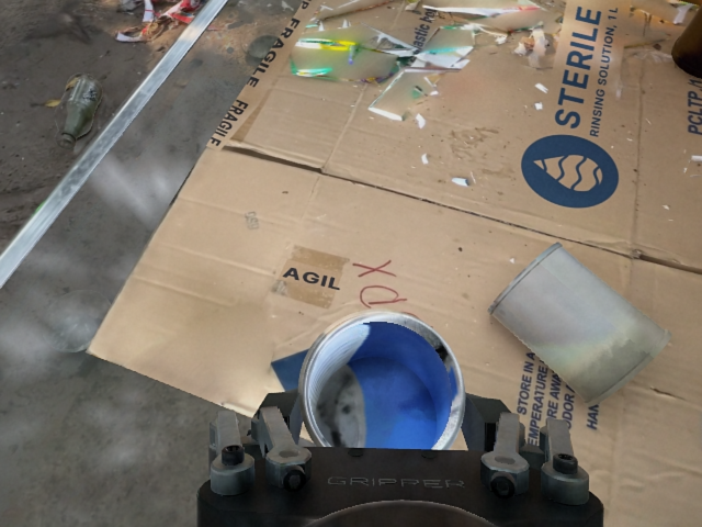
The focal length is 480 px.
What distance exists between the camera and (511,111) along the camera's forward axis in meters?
0.495

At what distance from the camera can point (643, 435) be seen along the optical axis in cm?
34.0

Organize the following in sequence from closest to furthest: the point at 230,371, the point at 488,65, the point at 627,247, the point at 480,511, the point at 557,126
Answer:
1. the point at 480,511
2. the point at 230,371
3. the point at 627,247
4. the point at 557,126
5. the point at 488,65

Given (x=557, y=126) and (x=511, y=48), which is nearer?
(x=557, y=126)

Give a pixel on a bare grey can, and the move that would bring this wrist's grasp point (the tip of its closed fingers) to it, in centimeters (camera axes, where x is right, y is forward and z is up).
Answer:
(601, 352), offset (14.9, 8.3, 0.3)

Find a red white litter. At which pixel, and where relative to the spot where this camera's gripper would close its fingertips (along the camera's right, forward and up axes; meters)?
[161,22], offset (-0.531, 1.079, 0.719)

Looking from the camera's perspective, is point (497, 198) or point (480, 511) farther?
point (497, 198)

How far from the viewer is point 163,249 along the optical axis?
41.6 cm

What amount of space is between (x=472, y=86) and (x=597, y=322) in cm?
30.4

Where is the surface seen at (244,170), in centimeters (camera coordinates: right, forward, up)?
(-10.3, 45.8, 8.9)

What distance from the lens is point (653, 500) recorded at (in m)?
0.320

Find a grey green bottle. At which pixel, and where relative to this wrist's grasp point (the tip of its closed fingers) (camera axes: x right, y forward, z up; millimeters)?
(78,102), offset (-636, 863, 428)

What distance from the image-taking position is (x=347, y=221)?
0.429m

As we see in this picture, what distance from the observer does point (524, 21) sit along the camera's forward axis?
0.562 metres

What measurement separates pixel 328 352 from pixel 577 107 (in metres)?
0.420

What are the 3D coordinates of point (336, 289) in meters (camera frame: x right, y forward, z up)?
(-0.012, 0.396, -0.021)

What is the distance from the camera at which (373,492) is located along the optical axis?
111 mm

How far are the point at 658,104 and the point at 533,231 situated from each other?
0.726 ft

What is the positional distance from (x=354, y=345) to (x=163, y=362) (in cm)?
19.6

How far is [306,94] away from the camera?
507 mm
